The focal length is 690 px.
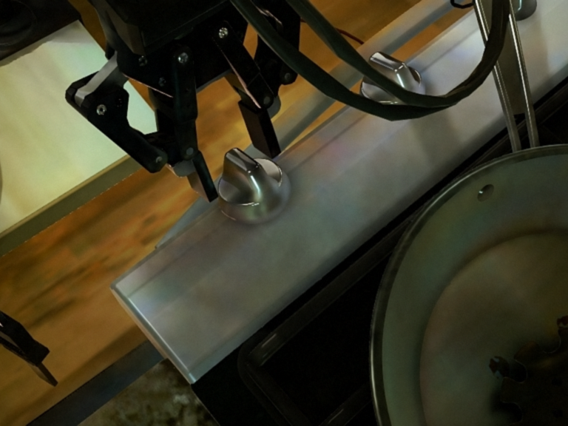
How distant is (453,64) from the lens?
0.502 metres

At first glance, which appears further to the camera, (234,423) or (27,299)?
(27,299)

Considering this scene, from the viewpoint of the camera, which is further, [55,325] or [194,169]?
[55,325]

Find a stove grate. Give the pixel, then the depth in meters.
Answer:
[257,358], 0.407 meters

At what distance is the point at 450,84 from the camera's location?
1.620 ft

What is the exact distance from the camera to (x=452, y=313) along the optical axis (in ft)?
1.347

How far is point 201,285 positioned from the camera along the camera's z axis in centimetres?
42.8

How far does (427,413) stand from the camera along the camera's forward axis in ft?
1.266

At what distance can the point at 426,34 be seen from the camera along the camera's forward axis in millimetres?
1670

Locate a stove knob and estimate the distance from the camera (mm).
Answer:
[262,199], 437 mm

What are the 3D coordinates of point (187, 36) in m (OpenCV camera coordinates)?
(-0.049, -0.090, 0.354)

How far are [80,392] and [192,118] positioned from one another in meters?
0.974

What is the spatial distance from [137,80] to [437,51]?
0.833 ft

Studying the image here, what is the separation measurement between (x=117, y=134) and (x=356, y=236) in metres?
0.169

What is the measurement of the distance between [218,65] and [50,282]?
1110 millimetres

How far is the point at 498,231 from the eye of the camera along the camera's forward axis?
42.8cm

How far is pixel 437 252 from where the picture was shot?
40.6 cm

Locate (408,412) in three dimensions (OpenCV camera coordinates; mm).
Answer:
(68, 109, 374)
